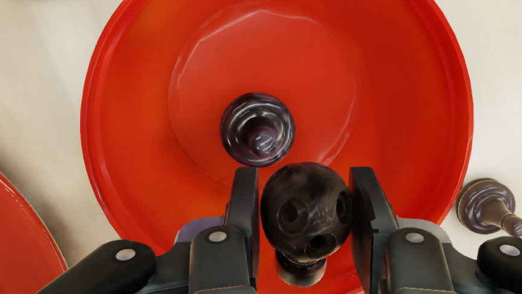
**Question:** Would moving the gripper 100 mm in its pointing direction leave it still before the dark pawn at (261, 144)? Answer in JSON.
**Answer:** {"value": false}

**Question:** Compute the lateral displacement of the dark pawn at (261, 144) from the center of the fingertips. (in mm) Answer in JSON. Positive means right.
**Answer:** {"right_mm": -15}

